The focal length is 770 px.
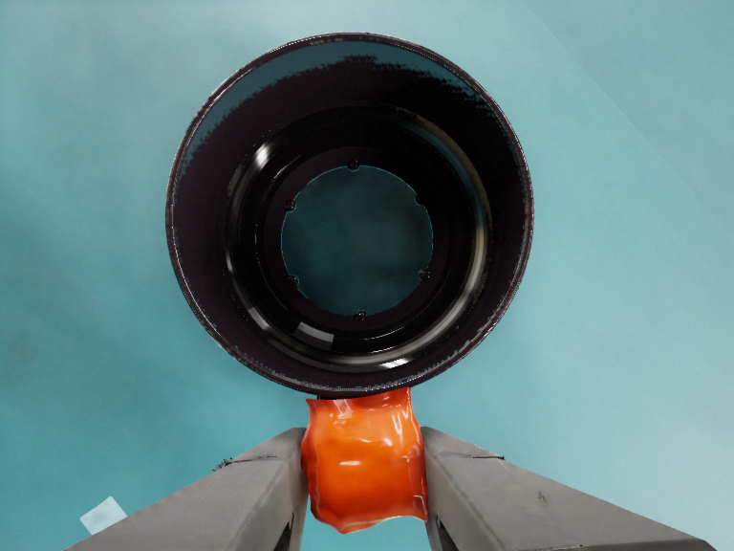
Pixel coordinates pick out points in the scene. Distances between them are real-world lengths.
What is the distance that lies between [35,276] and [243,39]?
92mm

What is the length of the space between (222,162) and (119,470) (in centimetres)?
9.8

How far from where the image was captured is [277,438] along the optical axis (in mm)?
152

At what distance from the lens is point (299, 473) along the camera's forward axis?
0.488 ft

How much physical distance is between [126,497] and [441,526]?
115mm

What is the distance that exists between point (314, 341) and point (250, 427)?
0.153 feet

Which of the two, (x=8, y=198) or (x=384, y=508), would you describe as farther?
(x=8, y=198)

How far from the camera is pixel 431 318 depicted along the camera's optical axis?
18.7 cm

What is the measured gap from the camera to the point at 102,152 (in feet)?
0.743

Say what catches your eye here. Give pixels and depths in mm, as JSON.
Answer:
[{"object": "black container", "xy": [406, 110], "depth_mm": 189}]

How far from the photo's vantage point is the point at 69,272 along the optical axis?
22.4 centimetres

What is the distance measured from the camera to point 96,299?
8.79 inches

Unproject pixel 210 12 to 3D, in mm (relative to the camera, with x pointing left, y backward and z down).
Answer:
(47, -229, -78)

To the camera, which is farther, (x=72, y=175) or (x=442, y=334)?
(x=72, y=175)

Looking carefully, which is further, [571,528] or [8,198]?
[8,198]

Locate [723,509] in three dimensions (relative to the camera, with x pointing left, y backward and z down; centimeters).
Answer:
(-10.0, -21.5, 6.5)

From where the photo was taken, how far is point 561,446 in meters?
0.217

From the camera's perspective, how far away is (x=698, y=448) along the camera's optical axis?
0.217 m
